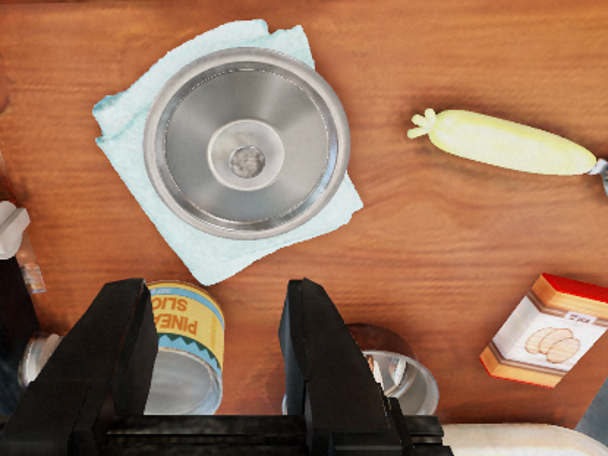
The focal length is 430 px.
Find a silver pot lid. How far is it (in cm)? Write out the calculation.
Location: (289, 144)
Edges: (142, 143), (350, 143)
Apparent span = 350 - 142 = 208 px
Physical span ≈ 9.9 cm
Depth = focal length * physical span / apparent span = 430 * 9.9 / 208 = 20.5 cm
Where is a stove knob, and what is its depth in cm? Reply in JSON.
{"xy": [2, 232], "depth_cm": 20.6}
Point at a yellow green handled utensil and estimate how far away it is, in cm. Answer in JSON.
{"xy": [531, 157], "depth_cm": 19.8}
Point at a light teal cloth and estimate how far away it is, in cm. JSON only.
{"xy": [213, 263], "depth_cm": 24.1}
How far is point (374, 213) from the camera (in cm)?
23.5
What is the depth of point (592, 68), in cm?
19.9
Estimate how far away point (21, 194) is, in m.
0.227
